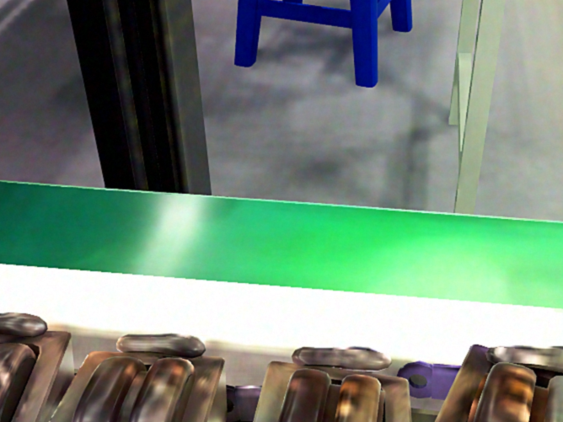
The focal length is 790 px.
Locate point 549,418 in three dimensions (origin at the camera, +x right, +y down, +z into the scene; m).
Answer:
(0.055, 0.043, 0.163)

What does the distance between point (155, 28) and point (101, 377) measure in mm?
639

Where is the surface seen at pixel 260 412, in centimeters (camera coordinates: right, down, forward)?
(-0.5, 4.6, 18.1)

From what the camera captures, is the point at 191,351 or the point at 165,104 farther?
the point at 165,104

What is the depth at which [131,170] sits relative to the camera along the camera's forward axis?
0.899m

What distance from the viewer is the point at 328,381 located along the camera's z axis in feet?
0.594

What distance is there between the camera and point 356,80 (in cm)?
185.1

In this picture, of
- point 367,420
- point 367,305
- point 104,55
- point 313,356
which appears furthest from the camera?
point 104,55

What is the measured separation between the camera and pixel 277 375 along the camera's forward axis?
0.636 ft

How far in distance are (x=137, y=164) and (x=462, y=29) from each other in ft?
3.025

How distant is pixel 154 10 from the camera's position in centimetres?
76.9

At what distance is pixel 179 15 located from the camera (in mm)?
820

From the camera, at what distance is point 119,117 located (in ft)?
2.811

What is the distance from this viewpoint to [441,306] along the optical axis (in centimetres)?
21.9

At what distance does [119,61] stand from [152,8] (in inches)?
2.69

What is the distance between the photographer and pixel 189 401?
0.607 feet

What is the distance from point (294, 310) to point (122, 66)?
0.627m

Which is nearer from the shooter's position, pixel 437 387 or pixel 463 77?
pixel 437 387

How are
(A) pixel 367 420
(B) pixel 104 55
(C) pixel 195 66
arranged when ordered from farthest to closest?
(C) pixel 195 66 > (B) pixel 104 55 > (A) pixel 367 420

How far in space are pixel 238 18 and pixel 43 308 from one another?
1729 millimetres

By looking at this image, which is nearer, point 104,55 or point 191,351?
point 191,351

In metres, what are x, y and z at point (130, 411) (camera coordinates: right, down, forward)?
(-0.034, 0.045, 0.175)
